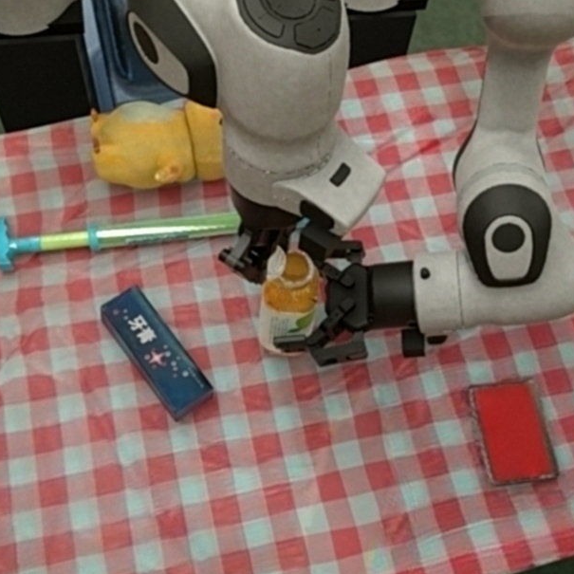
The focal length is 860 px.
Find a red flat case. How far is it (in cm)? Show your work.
Location: (506, 449)
Endpoints: (502, 381), (525, 482)
Size in pixels = √((525 − 502)² + (482 − 381)²) = 104 px
Actual size ≈ 12.3 cm
Distance = focal length × actual size / size in pixels = 860 × 12.3 / 104 = 101.7 cm
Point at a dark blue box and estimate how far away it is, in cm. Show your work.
Location: (170, 356)
Endpoints: (115, 297), (197, 408)
Size in pixels = √((197 − 115)² + (408 − 297)²) = 138 px
Actual size ≈ 16.6 cm
Distance = focal length × actual size / size in pixels = 860 × 16.6 / 138 = 103.4 cm
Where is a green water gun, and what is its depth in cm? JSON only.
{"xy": [147, 230], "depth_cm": 106.4}
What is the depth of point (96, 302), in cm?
105.1
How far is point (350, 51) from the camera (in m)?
1.33
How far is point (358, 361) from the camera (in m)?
1.04
